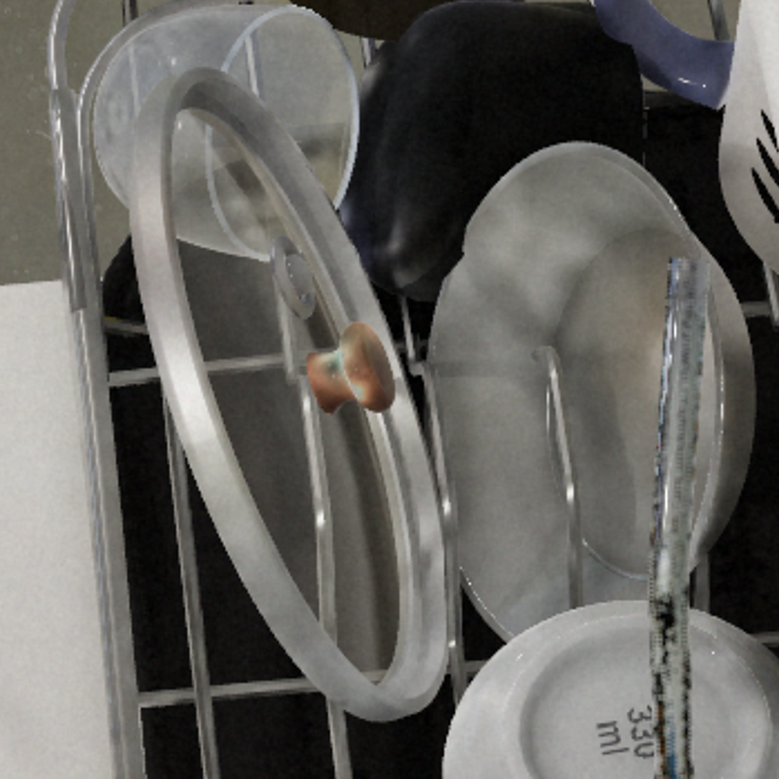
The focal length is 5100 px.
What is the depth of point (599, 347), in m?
1.24
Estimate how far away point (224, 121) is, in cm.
121.8
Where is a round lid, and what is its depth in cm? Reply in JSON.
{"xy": [208, 224], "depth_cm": 116.7}
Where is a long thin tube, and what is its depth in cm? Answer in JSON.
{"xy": [677, 757], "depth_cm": 102.2}
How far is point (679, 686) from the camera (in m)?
1.01
